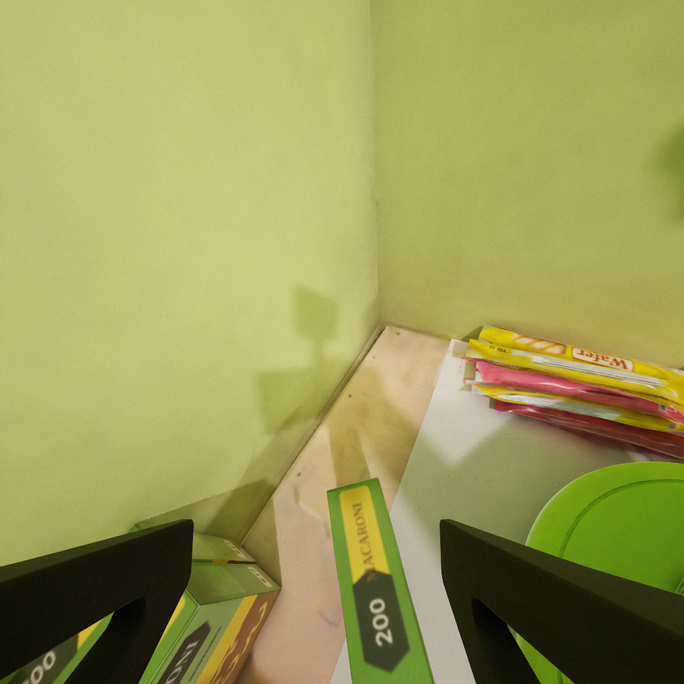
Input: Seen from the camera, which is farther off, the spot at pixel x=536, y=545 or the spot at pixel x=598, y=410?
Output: spot at pixel x=598, y=410
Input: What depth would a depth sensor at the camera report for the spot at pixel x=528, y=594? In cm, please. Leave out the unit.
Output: 3.3
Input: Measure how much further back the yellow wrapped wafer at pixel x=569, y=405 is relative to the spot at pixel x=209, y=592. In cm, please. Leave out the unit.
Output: 14.1
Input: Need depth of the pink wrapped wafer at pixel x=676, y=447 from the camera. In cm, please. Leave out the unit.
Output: 25.8
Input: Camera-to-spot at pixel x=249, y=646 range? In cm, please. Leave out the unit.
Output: 21.1
